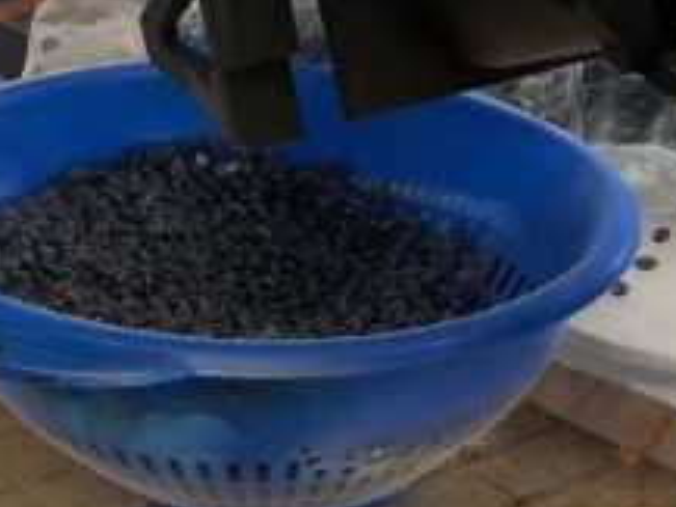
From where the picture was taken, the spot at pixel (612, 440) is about 0.776 m away.
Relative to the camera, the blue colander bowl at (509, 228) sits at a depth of 0.804 m.
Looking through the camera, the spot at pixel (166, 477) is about 0.671 m away.
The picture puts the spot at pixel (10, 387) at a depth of 0.675 m.
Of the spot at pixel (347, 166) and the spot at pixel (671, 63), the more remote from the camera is the spot at pixel (347, 166).
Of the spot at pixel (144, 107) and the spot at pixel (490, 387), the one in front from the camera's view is the spot at pixel (490, 387).
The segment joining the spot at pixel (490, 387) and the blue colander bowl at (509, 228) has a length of 0.140 m.
